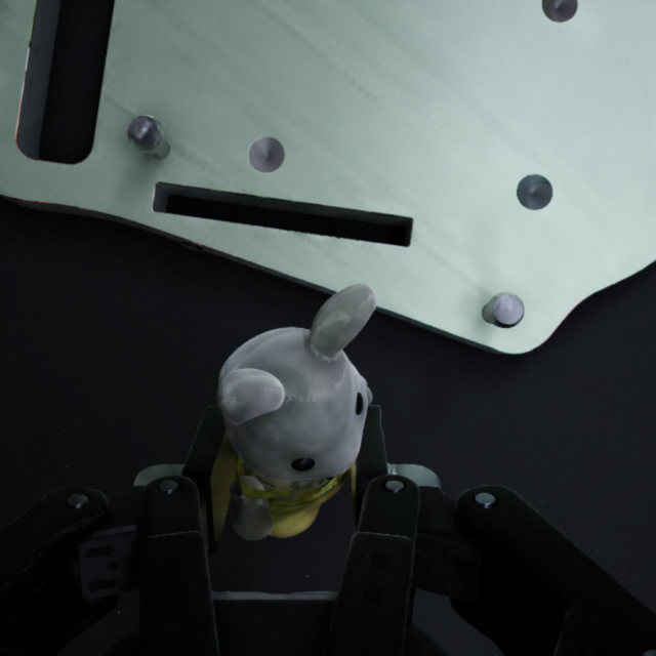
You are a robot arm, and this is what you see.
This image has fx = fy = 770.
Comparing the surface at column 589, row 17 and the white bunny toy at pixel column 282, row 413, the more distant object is the surface at column 589, row 17.
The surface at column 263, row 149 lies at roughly 0.28m from the camera.
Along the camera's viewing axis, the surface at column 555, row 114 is 0.28m out.
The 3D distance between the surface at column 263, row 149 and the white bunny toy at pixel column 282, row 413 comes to 0.16m.
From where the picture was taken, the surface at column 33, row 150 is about 0.30m away.
